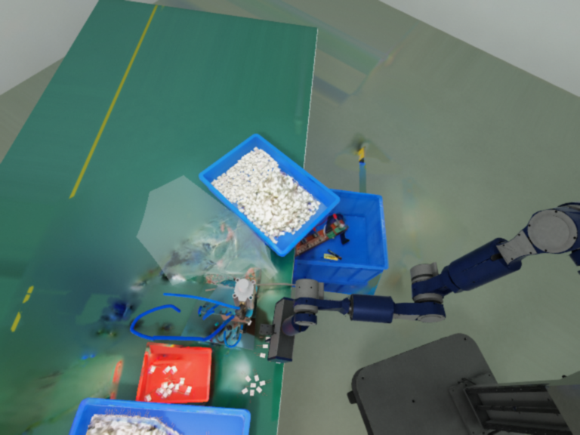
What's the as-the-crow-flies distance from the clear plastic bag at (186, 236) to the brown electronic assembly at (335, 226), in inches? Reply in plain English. Close to 35.2 inches.
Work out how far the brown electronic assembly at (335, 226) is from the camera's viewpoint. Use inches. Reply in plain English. It's roughly 70.9 inches from the lens.
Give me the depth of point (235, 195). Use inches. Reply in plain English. Maybe 50.2 inches.
